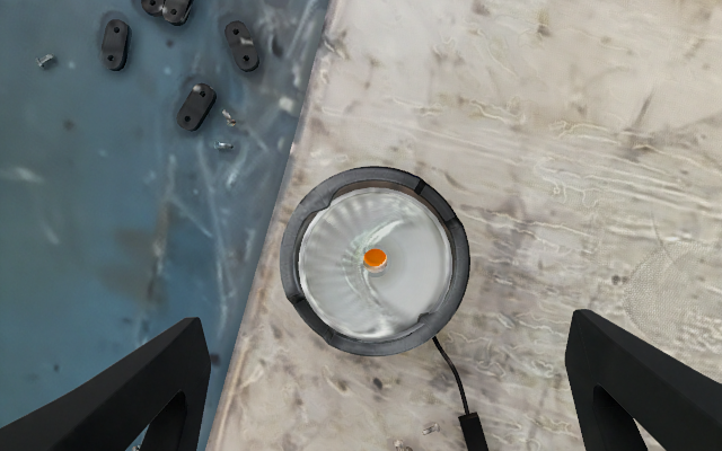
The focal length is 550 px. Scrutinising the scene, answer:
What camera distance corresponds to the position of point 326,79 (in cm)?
23.0

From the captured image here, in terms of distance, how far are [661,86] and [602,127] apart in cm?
2.9

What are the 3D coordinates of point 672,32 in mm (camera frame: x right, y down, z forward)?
(128, -79, 226)

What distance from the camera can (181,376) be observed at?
0.10 meters

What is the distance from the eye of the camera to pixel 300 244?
18.2cm

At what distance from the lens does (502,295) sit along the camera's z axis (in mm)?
229

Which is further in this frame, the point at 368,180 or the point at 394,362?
the point at 394,362

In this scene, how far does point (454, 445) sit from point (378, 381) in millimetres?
41

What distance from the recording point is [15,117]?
23.8 centimetres

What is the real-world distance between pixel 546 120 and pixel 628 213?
51 mm

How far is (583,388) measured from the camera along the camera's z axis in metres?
0.10

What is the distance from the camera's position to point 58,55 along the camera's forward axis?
0.24 metres

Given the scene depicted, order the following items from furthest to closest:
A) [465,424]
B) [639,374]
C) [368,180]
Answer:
[465,424] → [368,180] → [639,374]

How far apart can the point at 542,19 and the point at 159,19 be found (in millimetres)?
162

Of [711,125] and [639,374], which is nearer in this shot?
[639,374]

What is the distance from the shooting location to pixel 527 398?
22.9 centimetres

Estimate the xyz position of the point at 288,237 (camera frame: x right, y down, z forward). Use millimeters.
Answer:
(-23, 4, 176)
